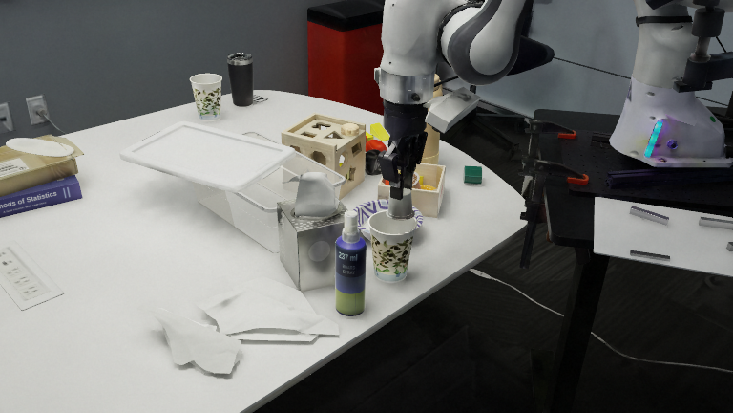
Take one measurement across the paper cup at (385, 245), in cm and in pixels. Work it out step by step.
Real span ≈ 7.2 cm
Opposite edges: (371, 243), (410, 251)
Span in the image = √((410 - 371)² + (251 - 243)²) = 40 px
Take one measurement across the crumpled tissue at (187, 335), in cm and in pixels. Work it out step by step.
Real span ≈ 7.5 cm
Opposite edges: (178, 364), (193, 320)
Span in the image = √((193 - 178)² + (364 - 320)²) = 46 px
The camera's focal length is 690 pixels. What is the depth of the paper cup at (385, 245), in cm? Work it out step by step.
Depth = focal length · real span / span in the image = 690 · 7.2 / 40 = 124.2 cm
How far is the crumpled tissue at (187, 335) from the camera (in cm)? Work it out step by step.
Depth = focal length · real span / span in the image = 690 · 7.5 / 46 = 112.5 cm
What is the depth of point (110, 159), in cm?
169.5
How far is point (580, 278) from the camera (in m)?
1.50
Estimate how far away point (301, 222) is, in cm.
120.1
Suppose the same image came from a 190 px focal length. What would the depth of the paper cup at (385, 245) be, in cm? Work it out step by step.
Depth = focal length · real span / span in the image = 190 · 7.2 / 40 = 34.2 cm
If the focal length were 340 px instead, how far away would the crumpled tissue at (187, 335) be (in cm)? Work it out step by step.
Depth = focal length · real span / span in the image = 340 · 7.5 / 46 = 55.4 cm
